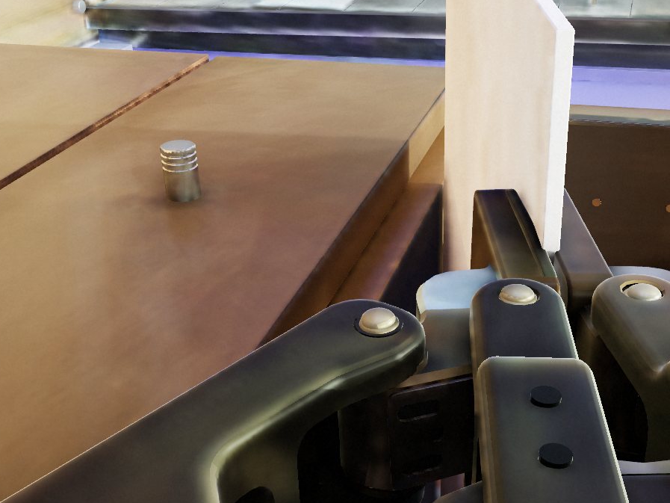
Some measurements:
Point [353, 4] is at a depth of 206 cm.
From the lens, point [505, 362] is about 10 cm away.
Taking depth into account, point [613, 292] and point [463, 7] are 16 cm apart.
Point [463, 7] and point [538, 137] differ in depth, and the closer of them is point [538, 137].
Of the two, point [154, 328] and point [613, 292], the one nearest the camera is point [613, 292].
